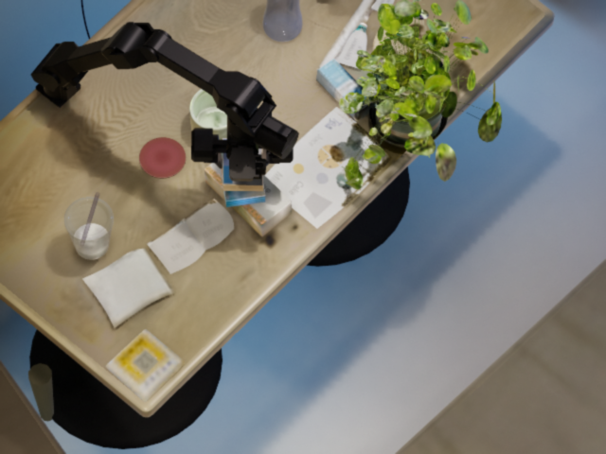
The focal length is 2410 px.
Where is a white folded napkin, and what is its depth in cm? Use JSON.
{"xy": [139, 280], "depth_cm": 449.0}
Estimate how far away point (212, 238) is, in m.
4.539
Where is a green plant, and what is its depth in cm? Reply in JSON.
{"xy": [410, 76], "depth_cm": 460.9}
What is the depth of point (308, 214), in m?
4.571
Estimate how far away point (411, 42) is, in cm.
457.0
